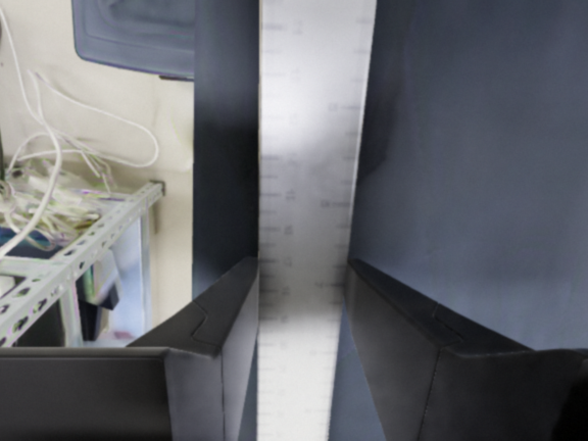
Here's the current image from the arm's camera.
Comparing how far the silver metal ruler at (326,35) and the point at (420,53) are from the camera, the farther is the point at (420,53).
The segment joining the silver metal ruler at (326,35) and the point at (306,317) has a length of 7.8 cm.
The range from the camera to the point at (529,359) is 4.2 cm.
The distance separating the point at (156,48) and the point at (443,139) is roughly 47.6 cm.
